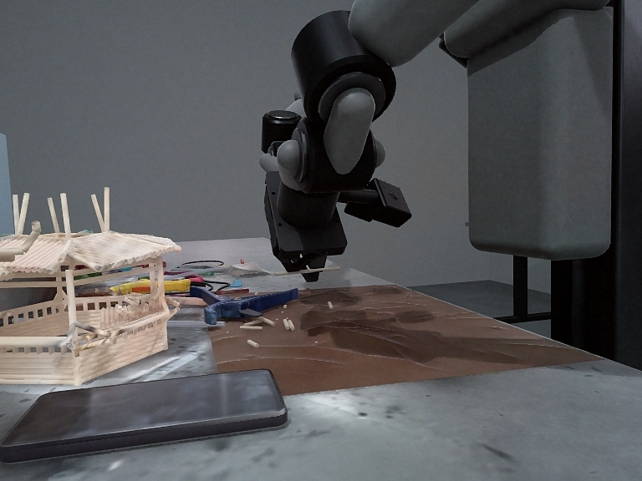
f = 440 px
(1) Find the depth of the blue pipe cutter near column 241, row 304. (Unit: cm)
Solution: 53.9 centimeters
(2) Give the 3D distance separating the black phone near column 96, row 429 and the blue pipe cutter near column 241, row 304. (Unit: cm)
Solution: 28.8 centimeters
(3) Less than 100 centimeters from the camera: is that where the yellow hot glue gun near column 180, row 287 is? (Y/N)
Solution: Y
(4) The black phone near column 96, row 429 further away than the unfinished stick pavilion near column 136, row 251? (Y/N)
Solution: N
(5) Which one is deeper in the image, the spot at pixel column 266, row 372 or the spot at pixel column 324, row 61?
Solution: the spot at pixel column 266, row 372
